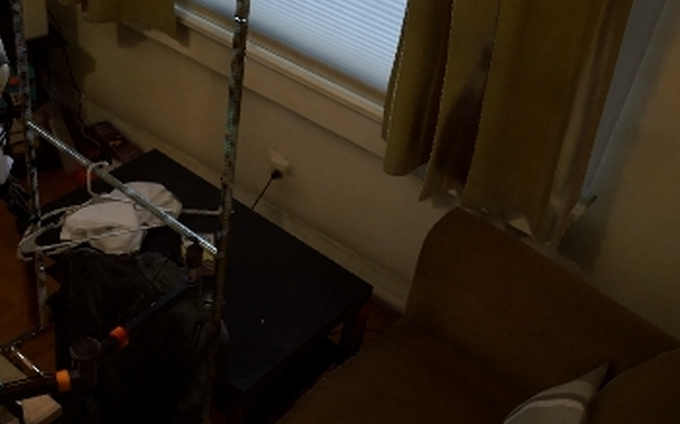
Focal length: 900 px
distance from the white coat hanger at pixel 26,242 to the metal clothes rack at pixel 237,43 is roughly 0.89 meters
The distance from the camera to the spot at pixel 163,343 comes out to 2.18 meters.
Of the spot at pixel 243,415 and the metal clothes rack at pixel 237,43, the more distant from the viewpoint is the spot at pixel 243,415.
